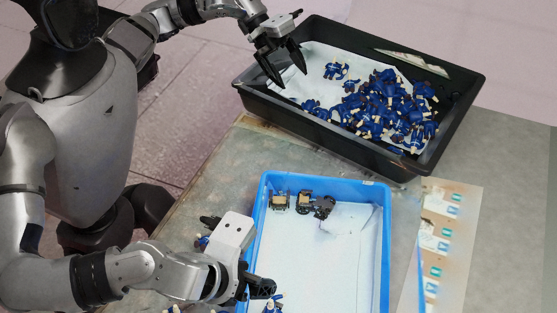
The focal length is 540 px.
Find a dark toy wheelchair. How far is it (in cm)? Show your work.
Location: (326, 206)
Edge pixels: (315, 217), (329, 195)
Size in pixels = √((329 - 315)² + (217 - 195)²) = 26 px
True size ≈ 4.9 cm
Depth = focal length × true size / size in pixels = 540 × 4.9 / 26 = 101.8 cm
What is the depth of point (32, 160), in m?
0.680
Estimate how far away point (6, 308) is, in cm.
61.6
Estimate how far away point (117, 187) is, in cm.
95.3
